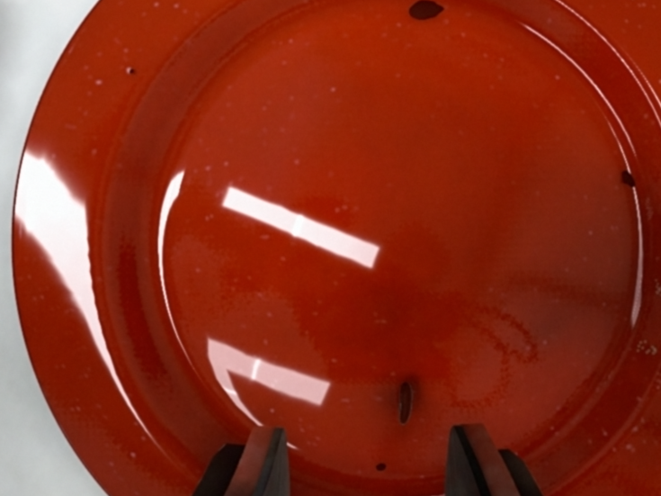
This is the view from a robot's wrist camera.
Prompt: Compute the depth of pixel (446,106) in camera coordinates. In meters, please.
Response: 0.122 m

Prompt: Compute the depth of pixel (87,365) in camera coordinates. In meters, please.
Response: 0.119 m

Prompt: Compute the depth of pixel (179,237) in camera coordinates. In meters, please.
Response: 0.133 m

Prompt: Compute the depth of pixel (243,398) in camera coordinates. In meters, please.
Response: 0.134 m

